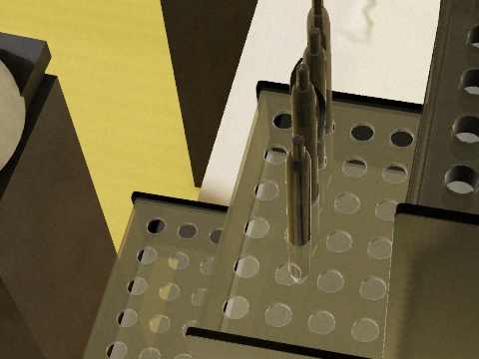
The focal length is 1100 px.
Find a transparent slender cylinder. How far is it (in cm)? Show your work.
Pixel: (296, 223)
Opposite edges: (286, 190), (311, 190)
Size in the image = 311 − 286 = 25 px
Real size ≈ 1.0 cm
Distance from the camera = focal length × real size / size in the image = 1100 × 1.0 / 25 = 44.0 cm
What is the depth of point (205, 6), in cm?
146.1
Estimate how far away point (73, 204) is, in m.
0.879
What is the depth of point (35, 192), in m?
0.795
